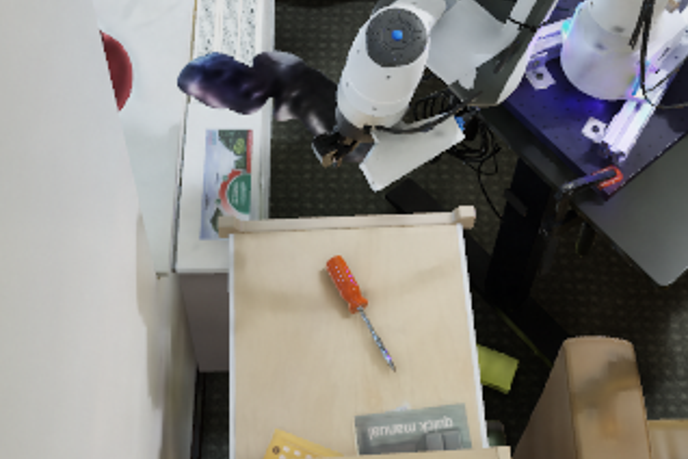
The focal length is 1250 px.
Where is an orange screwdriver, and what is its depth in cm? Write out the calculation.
Pixel: (338, 269)
Edges: (332, 257), (394, 372)
Size in the image = sqrt((394 - 332)^2 + (372 - 257)^2) = 131 px
Real size: about 18.9 cm
Depth = focal length * real size / size in the image = 1250 * 18.9 / 131 = 180.3 cm
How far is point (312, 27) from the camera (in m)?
2.961
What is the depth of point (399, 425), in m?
1.715
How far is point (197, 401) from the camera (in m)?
2.342
